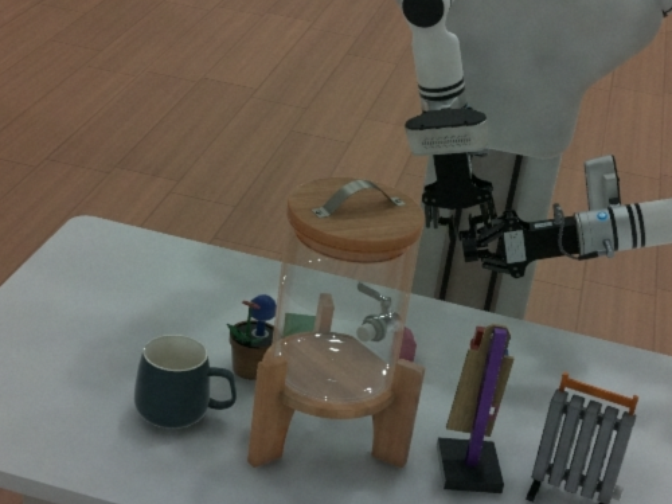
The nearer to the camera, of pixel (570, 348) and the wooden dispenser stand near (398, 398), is the wooden dispenser stand near (398, 398).
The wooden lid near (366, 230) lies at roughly 1.4 m from the camera.
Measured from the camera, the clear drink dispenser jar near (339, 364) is 1.4 m away.
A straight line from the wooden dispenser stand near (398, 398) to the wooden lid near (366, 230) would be 0.2 m long.
